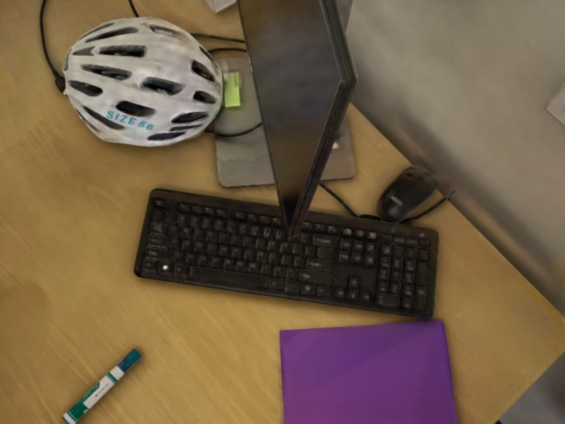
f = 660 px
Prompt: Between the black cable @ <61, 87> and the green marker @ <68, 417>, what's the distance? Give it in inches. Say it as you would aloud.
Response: Twenty-one inches.

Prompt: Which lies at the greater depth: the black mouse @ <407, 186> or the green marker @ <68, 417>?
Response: The black mouse.

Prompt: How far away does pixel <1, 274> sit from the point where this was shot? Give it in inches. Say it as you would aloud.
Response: Thirty-eight inches.

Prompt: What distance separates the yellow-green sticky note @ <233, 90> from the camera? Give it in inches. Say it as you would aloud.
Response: Forty-three inches.

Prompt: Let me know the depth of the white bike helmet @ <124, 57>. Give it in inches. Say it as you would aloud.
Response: Thirty-nine inches.

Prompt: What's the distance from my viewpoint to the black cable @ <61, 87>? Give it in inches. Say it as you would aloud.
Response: Forty-three inches.

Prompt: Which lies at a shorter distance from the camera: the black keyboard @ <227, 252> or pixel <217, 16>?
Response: The black keyboard @ <227, 252>.

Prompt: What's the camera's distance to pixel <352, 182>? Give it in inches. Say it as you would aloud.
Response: Forty-two inches.

